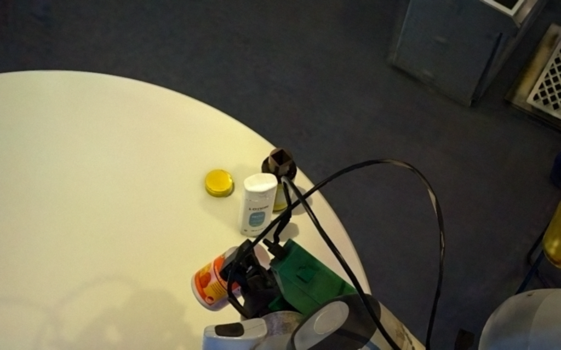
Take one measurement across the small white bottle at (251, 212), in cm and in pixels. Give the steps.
Physical size: about 4.7 cm
Edge pixels: (239, 211), (271, 216)
Size in the image = sqrt((271 - 239)^2 + (216 - 211)^2) = 32 px
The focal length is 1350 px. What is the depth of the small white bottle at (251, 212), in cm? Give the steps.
Distance = focal length * physical size / size in the image = 1350 * 4.7 / 32 = 198.3 cm
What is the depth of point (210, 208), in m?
1.939
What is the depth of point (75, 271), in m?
1.858
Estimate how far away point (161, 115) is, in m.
2.024
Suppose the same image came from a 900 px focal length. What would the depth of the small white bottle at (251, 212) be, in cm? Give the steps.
Distance = focal length * physical size / size in the image = 900 * 4.7 / 32 = 132.2 cm
